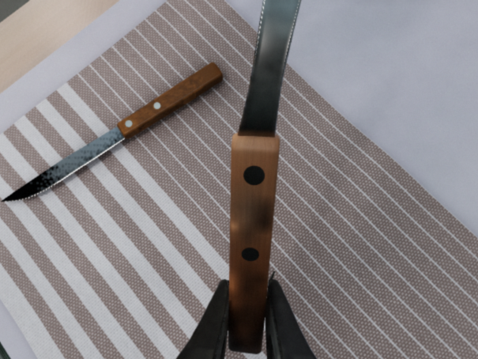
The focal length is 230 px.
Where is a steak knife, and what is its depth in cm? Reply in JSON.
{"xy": [66, 167], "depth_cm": 18.5}
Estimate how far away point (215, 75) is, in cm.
18.8
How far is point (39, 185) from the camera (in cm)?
18.3
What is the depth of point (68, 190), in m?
0.187
